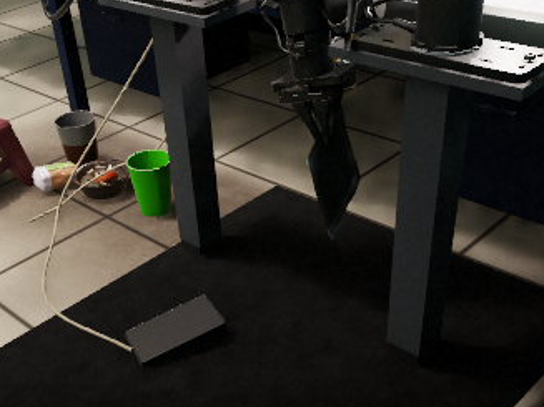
**Question:** Who's farther from the camera here, the point at 133,329 or the green cup at 152,193?
(A) the green cup at 152,193 (B) the point at 133,329
**Answer:** A

**Question:** Compute the depth of the point at 52,261 in camera coordinates.
(A) 0.7 m (B) 1.2 m (C) 2.3 m (D) 0.4 m
**Answer:** B

**Question:** The foot pedal at 193,324 from the green cup at 152,193, distance?
(A) 0.4 m (B) 0.7 m
**Answer:** A

**Question:** Give the 3D distance separating the point at 27,122 and the point at 133,329.
(A) 0.4 m (B) 0.9 m
**Answer:** B

**Question:** Could you estimate how far the foot pedal at 193,324 is from the camera?
(A) 2.2 m (B) 0.5 m (C) 1.0 m
**Answer:** C

**Question:** depth of the point at 42,150
(A) 3.1 m (B) 0.9 m (C) 5.9 m (D) 1.6 m
**Answer:** D

